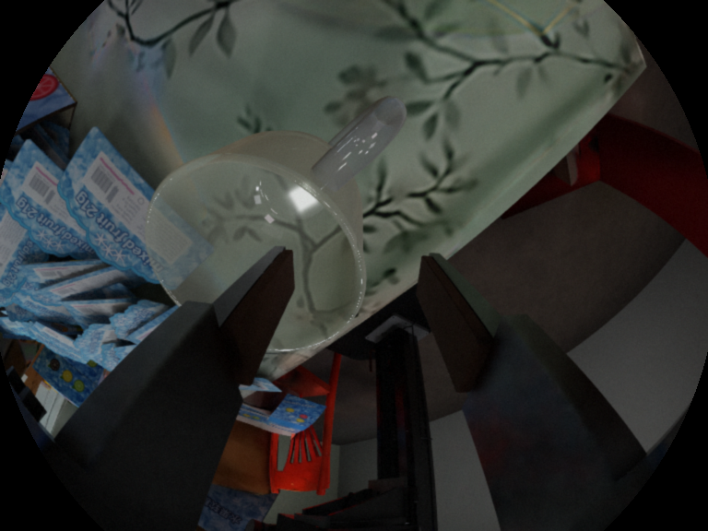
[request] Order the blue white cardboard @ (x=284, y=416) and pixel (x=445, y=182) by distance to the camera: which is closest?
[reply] pixel (x=445, y=182)
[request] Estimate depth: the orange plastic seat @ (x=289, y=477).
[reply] approximately 771 mm
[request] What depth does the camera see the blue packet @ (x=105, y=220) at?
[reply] approximately 123 mm
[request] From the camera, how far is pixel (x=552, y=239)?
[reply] approximately 1000 mm
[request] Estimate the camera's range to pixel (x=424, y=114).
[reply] approximately 126 mm
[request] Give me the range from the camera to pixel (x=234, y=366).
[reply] approximately 43 mm
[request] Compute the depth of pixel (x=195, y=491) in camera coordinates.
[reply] approximately 22 mm
